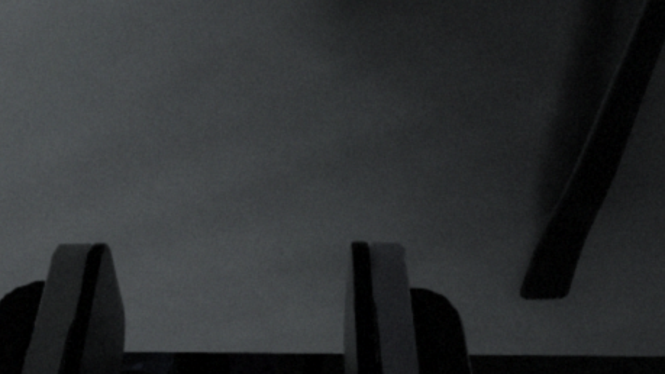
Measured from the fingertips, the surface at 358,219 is 9.9 centimetres away.
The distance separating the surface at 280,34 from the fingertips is 6.8 centimetres.
